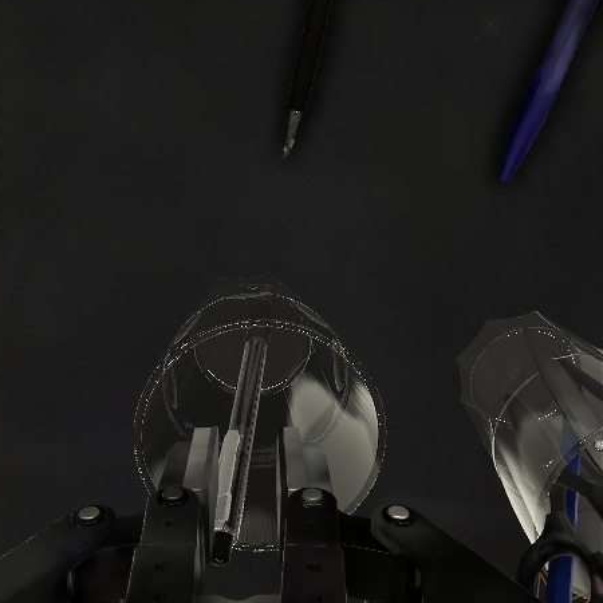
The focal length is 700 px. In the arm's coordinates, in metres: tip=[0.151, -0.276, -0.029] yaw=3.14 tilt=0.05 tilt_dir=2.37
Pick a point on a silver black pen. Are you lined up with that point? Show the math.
Silver black pen: pixel (304, 56)
Spot straight below the gripper: (243, 370)
Offset right in the picture: about 0.027 m
Offset up in the picture: about 0.112 m
Picture right, in the arm's axes = (cos(yaw), sin(yaw)) = (cos(3.14), sin(3.14)) = (-1.000, 0.002)
Picture up, in the arm's axes = (-sin(yaw), cos(yaw)) = (-0.002, -1.000)
Move = offset right * picture right + offset up * picture up = 0.027 * (-1.000, 0.002) + 0.112 * (-0.002, -1.000) = (-0.027, -0.112) m
Goal = tip + move = (0.151, -0.276) + (-0.027, -0.112) = (0.124, -0.388) m
Length of the move = sqrt((-0.027)^2 + (-0.112)^2) = 0.115 m
Lined up (within 0.02 m)? 0.115 >= 0.02, so no
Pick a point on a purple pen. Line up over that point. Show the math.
Purple pen: pixel (535, 107)
Spot straight below the gripper: (243, 370)
Offset right in the picture: about 0.123 m
Offset up in the picture: about 0.093 m
Picture right, in the arm's axes = (cos(yaw), sin(yaw)) = (cos(3.14), sin(3.14)) = (-1.000, 0.002)
Picture up, in the arm's axes = (-sin(yaw), cos(yaw)) = (-0.002, -1.000)
Move = offset right * picture right + offset up * picture up = 0.123 * (-1.000, 0.002) + 0.093 * (-0.002, -1.000) = (-0.123, -0.093) m
Goal = tip + move = (0.151, -0.276) + (-0.123, -0.093) = (0.028, -0.369) m
Length of the move = sqrt((-0.123)^2 + (-0.093)^2) = 0.154 m
Lined up before moving (within 0.02 m)? 0.154 >= 0.02, so no
